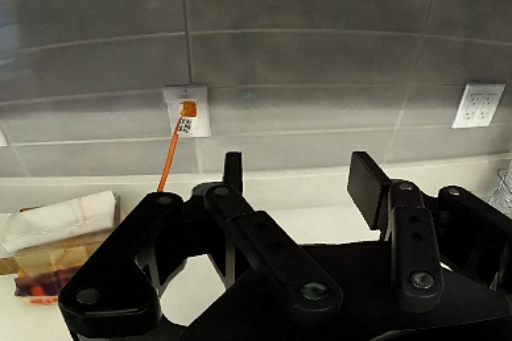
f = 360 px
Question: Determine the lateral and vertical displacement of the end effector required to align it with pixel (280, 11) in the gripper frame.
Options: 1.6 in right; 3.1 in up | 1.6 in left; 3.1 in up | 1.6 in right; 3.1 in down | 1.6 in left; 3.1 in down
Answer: 1.6 in right; 3.1 in up

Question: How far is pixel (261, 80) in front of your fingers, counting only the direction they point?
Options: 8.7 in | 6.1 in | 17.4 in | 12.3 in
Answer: 17.4 in

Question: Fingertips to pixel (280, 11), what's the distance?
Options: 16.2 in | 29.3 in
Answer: 16.2 in

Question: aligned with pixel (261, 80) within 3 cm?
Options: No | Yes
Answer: No

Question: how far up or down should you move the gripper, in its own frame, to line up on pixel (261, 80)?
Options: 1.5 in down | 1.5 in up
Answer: 1.5 in down

